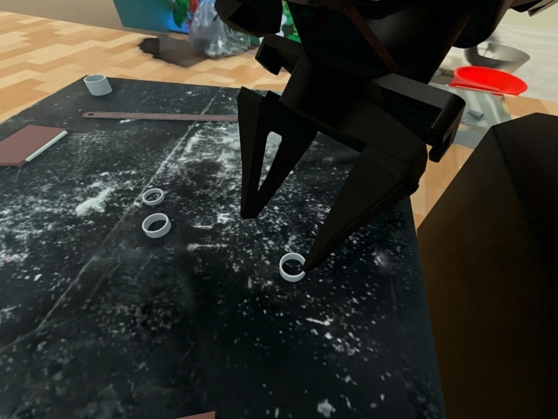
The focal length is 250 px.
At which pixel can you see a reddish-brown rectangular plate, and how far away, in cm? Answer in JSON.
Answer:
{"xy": [20, 153], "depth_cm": 27.5}

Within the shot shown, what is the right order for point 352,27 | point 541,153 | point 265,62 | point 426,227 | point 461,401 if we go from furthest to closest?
1. point 426,227
2. point 541,153
3. point 461,401
4. point 265,62
5. point 352,27

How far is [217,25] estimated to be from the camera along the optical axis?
3.432 ft

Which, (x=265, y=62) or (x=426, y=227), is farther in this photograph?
(x=426, y=227)

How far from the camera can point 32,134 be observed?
297 mm

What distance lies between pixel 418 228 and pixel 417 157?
39.1cm

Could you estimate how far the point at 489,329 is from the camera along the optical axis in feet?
0.637

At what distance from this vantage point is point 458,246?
0.276m

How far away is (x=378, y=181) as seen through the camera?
0.309ft

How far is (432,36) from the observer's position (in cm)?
9.8

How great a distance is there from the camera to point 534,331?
155 mm

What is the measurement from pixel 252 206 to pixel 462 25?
0.141 m

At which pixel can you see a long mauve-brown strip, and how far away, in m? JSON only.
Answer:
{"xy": [149, 116], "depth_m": 0.330}

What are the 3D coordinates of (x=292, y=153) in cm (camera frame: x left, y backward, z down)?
(-1.0, -17.0, -3.9)

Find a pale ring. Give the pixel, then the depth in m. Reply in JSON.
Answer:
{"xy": [299, 257], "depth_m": 0.190}

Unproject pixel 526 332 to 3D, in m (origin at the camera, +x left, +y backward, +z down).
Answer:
(-0.168, -0.160, 0.083)

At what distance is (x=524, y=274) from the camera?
0.174 metres

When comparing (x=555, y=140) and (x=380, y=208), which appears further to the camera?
(x=555, y=140)

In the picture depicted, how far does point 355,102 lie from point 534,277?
185 mm

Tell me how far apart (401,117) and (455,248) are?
9.40 inches
